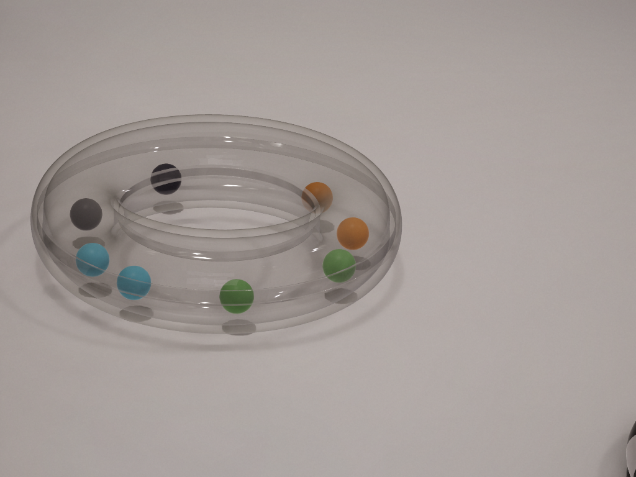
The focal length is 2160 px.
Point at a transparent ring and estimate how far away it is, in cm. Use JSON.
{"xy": [318, 251], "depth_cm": 46.2}
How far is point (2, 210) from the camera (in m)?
0.519
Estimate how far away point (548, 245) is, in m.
0.516
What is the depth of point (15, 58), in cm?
60.8
